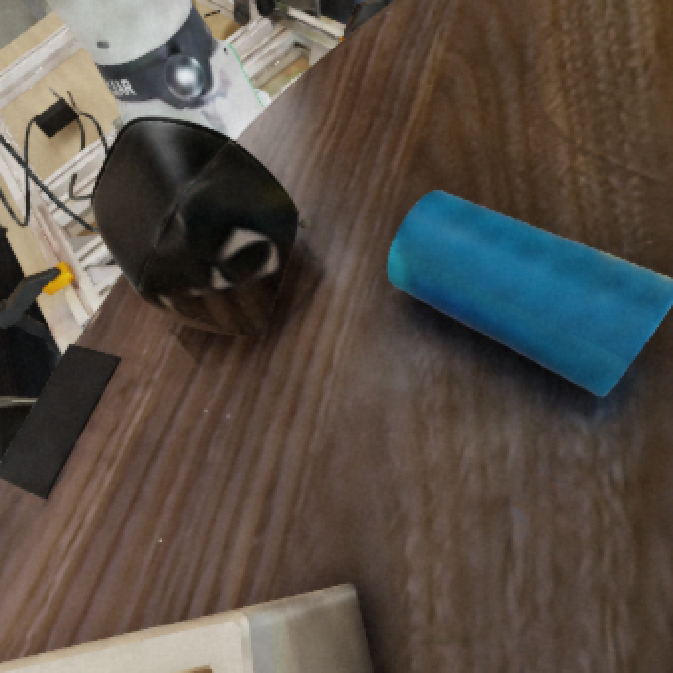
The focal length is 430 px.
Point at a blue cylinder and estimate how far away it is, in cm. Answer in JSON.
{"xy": [547, 297], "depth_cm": 9.3}
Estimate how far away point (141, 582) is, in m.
0.12
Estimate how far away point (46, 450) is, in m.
0.14
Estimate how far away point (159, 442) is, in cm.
13.6
